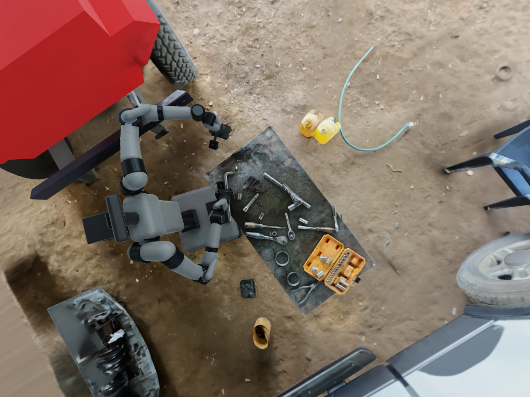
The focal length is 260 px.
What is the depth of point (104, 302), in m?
2.27
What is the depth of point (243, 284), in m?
2.18
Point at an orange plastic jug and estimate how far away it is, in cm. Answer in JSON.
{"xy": [313, 116], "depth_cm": 201.2}
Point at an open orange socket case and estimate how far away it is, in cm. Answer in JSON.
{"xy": [323, 248], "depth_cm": 144.2}
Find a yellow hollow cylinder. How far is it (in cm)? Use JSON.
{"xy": [260, 340], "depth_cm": 205.4}
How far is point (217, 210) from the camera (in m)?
1.33
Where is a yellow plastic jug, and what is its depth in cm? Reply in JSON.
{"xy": [322, 132], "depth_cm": 197.9}
